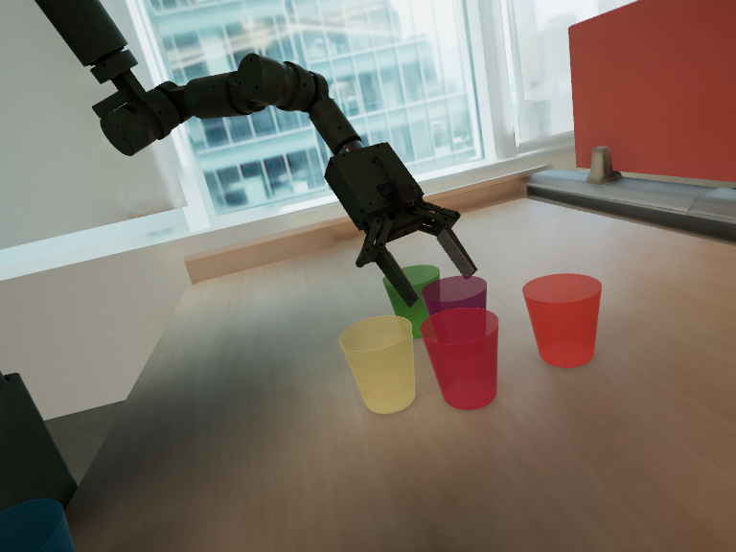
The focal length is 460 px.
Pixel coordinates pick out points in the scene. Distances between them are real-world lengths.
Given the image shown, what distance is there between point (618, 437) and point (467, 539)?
0.521ft

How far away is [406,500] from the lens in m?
0.368

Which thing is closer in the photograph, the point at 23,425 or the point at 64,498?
the point at 23,425

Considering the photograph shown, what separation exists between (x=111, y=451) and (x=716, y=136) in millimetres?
977

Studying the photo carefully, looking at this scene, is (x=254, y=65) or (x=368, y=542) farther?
(x=254, y=65)

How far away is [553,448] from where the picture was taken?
387mm

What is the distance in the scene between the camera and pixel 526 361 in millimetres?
515

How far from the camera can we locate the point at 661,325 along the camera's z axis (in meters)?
0.527

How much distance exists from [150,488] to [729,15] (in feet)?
3.174

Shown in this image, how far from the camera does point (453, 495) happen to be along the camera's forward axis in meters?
0.362

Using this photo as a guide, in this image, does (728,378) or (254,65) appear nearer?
(728,378)

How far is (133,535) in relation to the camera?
0.395 m

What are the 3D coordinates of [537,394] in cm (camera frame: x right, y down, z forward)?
(16.8, 11.8, 45.8)

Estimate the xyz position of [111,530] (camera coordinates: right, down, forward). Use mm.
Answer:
(-226, 224, 406)

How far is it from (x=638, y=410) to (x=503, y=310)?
0.255 metres

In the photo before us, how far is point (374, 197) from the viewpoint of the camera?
570 millimetres

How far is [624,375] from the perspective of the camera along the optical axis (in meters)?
0.457

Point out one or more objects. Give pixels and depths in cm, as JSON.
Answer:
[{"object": "yellow plastic cup", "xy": [391, 364], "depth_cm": 45.0}, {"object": "red plastic cup", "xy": [474, 333], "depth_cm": 48.9}]
